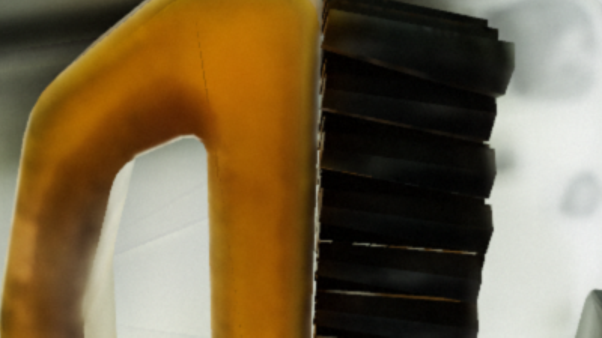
> How far is it, along the gripper's heading, from the fingertips to the point at [342, 175]? I need it in centimetres.
0.6 centimeters
> Which direction, left or right, aligns the end effector with the point at [401, 2]?
right
> Am I to the right of the point at [342, 175], meaning I should slide left?
no
> Tell me the along-axis distance from the gripper's tips to the point at [327, 9]. I need it in centimetres.
0.8 centimeters
> How far to the side of the end effector does the point at [327, 9] lie? I need it in centimetres.
right by 0.8 centimeters
> How far forward is the point at [401, 2], measured from the fingertips along where the gripper points? I need it in centimetres.
1.3 centimeters
